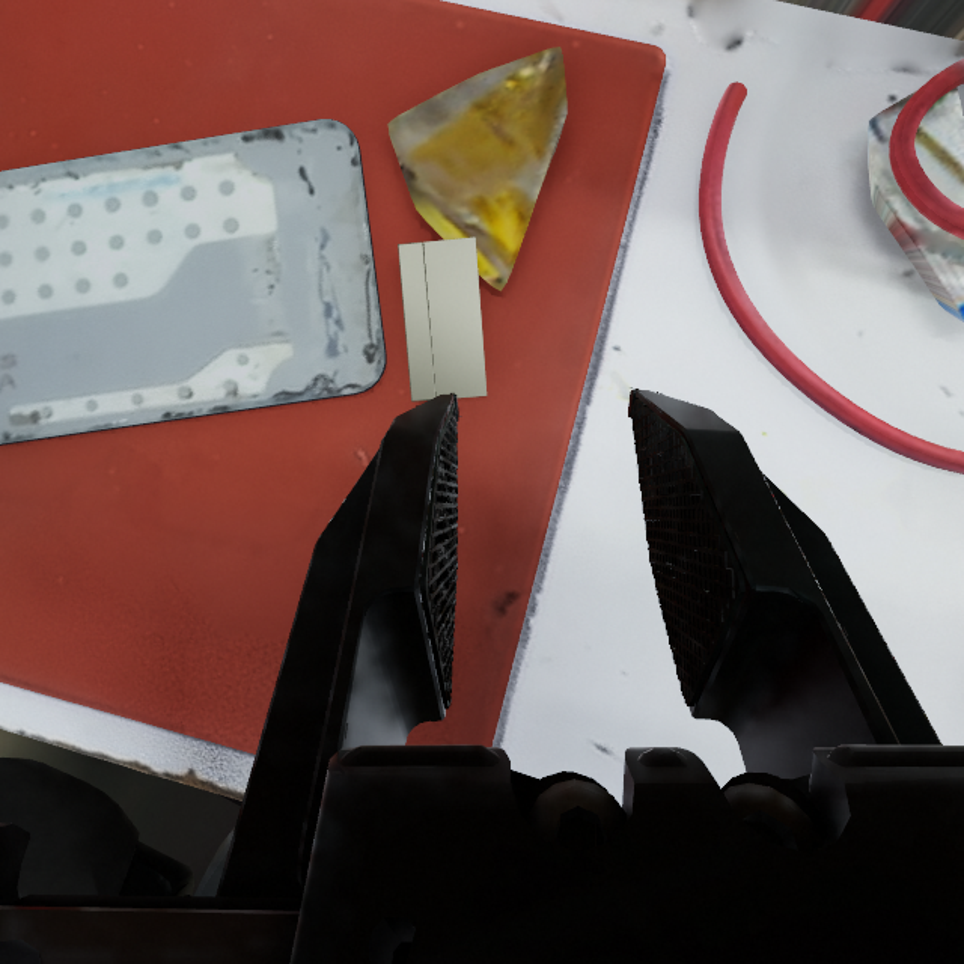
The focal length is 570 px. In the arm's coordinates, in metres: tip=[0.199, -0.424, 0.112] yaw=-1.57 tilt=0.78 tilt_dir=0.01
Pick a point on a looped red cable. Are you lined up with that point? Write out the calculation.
Looped red cable: pixel (949, 79)
Going straight down, the gripper lands at: (527, 430)
Gap right in the image ≈ 0.096 m
Gap up in the image ≈ 0.077 m
Image right, in the arm's axes = (cos(yaw), sin(yaw)) = (cos(-1.57), sin(-1.57)) = (0.001, -1.000)
Image up, in the arm's axes = (-sin(yaw), cos(yaw)) = (1.000, 0.001)
Move = gap right * image right + gap up * image up = 0.096 * (0.001, -1.000) + 0.077 * (1.000, 0.001) = (0.077, -0.096) m
Target = tip + move = (0.199, -0.424) + (0.077, -0.096) = (0.276, -0.520) m
Distance to move = sqrt(0.077^2 + (-0.096)^2) = 0.123 m
Lined up (within 0.02 m)? 0.123 >= 0.02, so no
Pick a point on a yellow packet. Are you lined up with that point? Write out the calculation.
Yellow packet: pixel (494, 179)
Going straight down, the gripper lands at: (527, 430)
Gap right in the image ≈ -0.007 m
Gap up in the image ≈ 0.062 m
Image right, in the arm's axes = (cos(yaw), sin(yaw)) = (cos(-1.57), sin(-1.57)) = (0.001, -1.000)
Image up, in the arm's axes = (-sin(yaw), cos(yaw)) = (1.000, 0.001)
Move = gap right * image right + gap up * image up = -0.007 * (0.001, -1.000) + 0.062 * (1.000, 0.001) = (0.062, 0.007) m
Target = tip + move = (0.199, -0.424) + (0.062, 0.007) = (0.261, -0.417) m
Distance to move = sqrt(0.062^2 + 0.007^2) = 0.062 m
Lined up (within 0.02 m)? 0.062 >= 0.02, so no
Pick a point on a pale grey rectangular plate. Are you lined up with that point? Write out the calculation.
Pale grey rectangular plate: pixel (433, 279)
Going straight down, the gripper lands at: (527, 430)
Gap right in the image ≈ -0.023 m
Gap up in the image ≈ 0.038 m
Image right, in the arm's axes = (cos(yaw), sin(yaw)) = (cos(-1.57), sin(-1.57)) = (0.001, -1.000)
Image up, in the arm's axes = (-sin(yaw), cos(yaw)) = (1.000, 0.001)
Move = gap right * image right + gap up * image up = -0.023 * (0.001, -1.000) + 0.038 * (1.000, 0.001) = (0.038, 0.023) m
Target = tip + move = (0.199, -0.424) + (0.038, 0.023) = (0.237, -0.401) m
Distance to move = sqrt(0.038^2 + 0.023^2) = 0.044 m
Lined up (within 0.02 m)? 0.044 >= 0.02, so no
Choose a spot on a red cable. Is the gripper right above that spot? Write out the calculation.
Red cable: pixel (719, 261)
Going straight down, the gripper lands at: (527, 430)
Gap right in the image ≈ 0.049 m
Gap up in the image ≈ 0.042 m
Image right, in the arm's axes = (cos(yaw), sin(yaw)) = (cos(-1.57), sin(-1.57)) = (0.001, -1.000)
Image up, in the arm's axes = (-sin(yaw), cos(yaw)) = (1.000, 0.001)
Move = gap right * image right + gap up * image up = 0.049 * (0.001, -1.000) + 0.042 * (1.000, 0.001) = (0.042, -0.049) m
Target = tip + move = (0.199, -0.424) + (0.042, -0.049) = (0.241, -0.473) m
Distance to move = sqrt(0.042^2 + (-0.049)^2) = 0.065 m
Lined up (within 0.02 m)? 0.065 >= 0.02, so no
